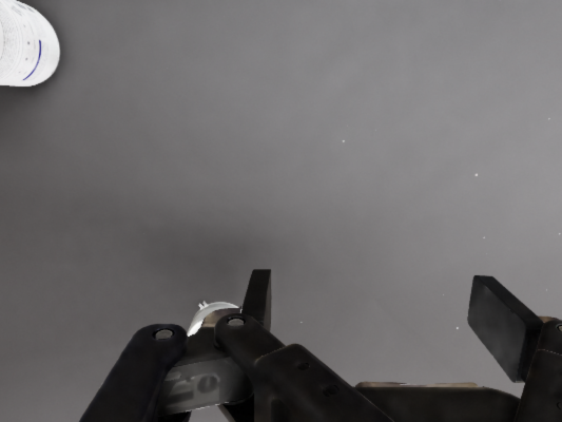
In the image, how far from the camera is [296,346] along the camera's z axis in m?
0.093

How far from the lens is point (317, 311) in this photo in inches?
14.80

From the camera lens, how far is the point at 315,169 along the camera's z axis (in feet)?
1.118

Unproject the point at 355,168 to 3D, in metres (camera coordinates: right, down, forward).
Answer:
(0.065, -0.037, 0.340)

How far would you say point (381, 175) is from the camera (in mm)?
341

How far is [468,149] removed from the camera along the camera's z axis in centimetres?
33.4

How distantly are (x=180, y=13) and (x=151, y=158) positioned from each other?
11.7 centimetres

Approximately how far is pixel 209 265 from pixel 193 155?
0.326ft

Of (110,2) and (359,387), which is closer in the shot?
(359,387)

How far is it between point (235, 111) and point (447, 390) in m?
0.280

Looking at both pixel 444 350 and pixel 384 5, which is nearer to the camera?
pixel 384 5

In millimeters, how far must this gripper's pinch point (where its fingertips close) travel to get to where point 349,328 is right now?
232

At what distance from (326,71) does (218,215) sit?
0.151 m

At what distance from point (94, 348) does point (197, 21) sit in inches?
12.15

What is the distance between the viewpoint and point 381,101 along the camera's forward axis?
1.067 ft

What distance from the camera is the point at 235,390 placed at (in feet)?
0.363

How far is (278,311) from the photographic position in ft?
1.234

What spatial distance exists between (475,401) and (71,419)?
0.443 metres

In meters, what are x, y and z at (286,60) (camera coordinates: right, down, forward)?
(0.004, -0.120, 0.318)

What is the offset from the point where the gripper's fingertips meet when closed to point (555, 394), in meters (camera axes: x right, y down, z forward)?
(0.020, 0.007, -0.088)

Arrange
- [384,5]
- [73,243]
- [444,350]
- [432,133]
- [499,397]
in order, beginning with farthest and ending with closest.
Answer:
[444,350], [73,243], [432,133], [384,5], [499,397]

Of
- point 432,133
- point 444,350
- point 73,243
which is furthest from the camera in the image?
point 444,350

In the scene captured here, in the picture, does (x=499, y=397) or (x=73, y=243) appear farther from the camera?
(x=73, y=243)

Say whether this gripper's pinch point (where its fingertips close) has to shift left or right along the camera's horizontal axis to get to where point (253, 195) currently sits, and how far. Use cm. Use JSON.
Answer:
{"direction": "left", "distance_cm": 5.9}

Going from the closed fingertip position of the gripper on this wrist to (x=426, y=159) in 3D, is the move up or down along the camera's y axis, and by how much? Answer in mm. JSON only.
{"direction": "up", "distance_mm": 74}

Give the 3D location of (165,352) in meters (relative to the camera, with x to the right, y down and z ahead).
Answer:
(-0.028, 0.035, 0.099)

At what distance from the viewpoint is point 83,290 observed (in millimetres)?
373
